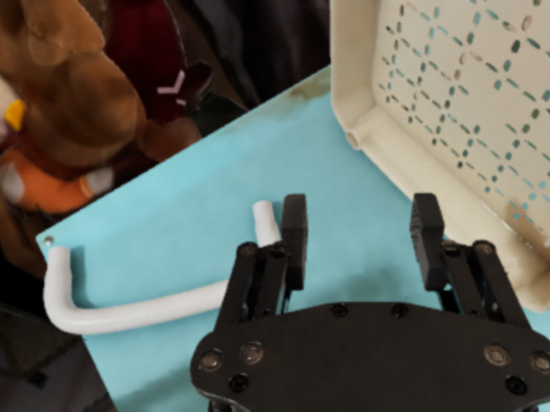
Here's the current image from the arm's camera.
Which of the point at 493,261 and the brown plush toy at 73,67 is at the greater distance from the camera? Tell me briefly.
Answer:
The brown plush toy at 73,67, I'd say.
How far is the orange plush toy at 22,176 from where the picture was taken? Tell me briefly.
Answer:
60.5 centimetres or so.
What's the camera depth reading for the point at 123,355? Tell me briefly.
Answer:
38.0 centimetres.
Let me know the depth of the point at 282,189. Tell me briefly.
Answer:
Looks like 43.4 centimetres.
Find the depth of the point at 251,89. Answer in a sentence.
Answer:
The camera is 82.9 centimetres from the point at 251,89.
